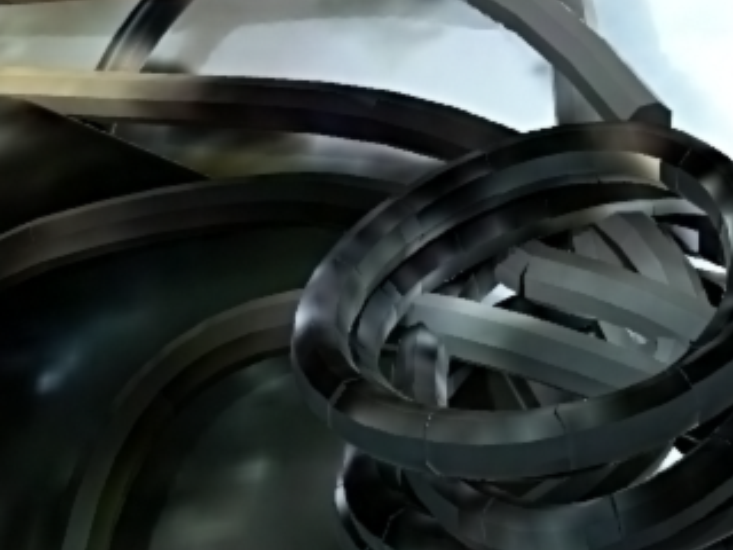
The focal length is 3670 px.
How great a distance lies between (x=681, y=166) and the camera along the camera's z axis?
0.481 meters

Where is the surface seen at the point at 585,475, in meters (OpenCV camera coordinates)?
(0.028, 0.025, 0.465)

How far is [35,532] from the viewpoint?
0.500 m

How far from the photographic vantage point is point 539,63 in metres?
0.562

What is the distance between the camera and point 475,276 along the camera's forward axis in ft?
1.618

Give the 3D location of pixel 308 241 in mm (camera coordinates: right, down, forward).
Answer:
(-8, -5, 521)

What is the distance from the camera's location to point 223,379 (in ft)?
1.665

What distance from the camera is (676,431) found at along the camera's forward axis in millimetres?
432

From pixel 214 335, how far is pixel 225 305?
2.5 centimetres

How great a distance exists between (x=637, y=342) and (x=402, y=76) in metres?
0.104

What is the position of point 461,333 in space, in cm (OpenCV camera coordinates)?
(1.2, 0.8, 47.9)

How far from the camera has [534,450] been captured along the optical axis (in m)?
0.430

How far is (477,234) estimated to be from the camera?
0.489m

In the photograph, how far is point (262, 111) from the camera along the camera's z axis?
1.768ft
